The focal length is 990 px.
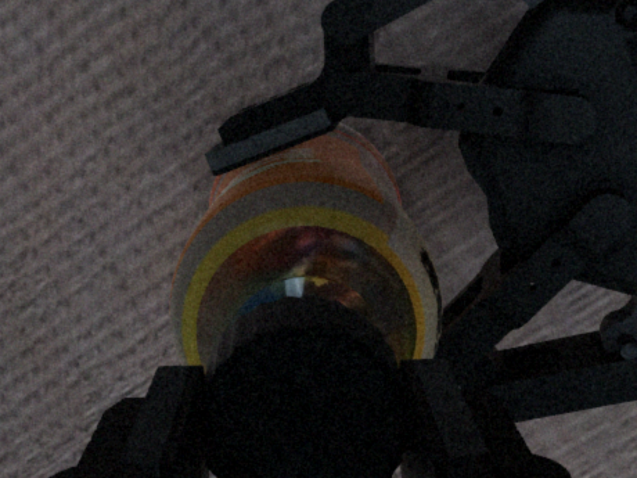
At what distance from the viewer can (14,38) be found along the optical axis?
36.5 centimetres

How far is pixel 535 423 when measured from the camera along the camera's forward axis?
0.404 m

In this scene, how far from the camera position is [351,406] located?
0.144 meters

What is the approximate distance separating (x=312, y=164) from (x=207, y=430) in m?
0.110

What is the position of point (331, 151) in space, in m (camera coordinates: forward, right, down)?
(0.288, 0.004, -0.025)

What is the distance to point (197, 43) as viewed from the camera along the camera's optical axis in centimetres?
36.7

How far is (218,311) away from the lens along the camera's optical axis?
0.205 meters

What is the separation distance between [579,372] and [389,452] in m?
0.141

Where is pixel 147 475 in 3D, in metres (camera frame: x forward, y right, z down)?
(0.119, -0.020, 0.028)

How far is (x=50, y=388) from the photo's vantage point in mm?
397

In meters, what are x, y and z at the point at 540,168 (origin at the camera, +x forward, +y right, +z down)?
(0.260, 0.058, -0.019)

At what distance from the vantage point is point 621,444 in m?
0.407

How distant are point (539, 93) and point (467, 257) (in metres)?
0.148

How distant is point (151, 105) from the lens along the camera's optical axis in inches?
14.64

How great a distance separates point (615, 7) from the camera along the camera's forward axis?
24.8 centimetres
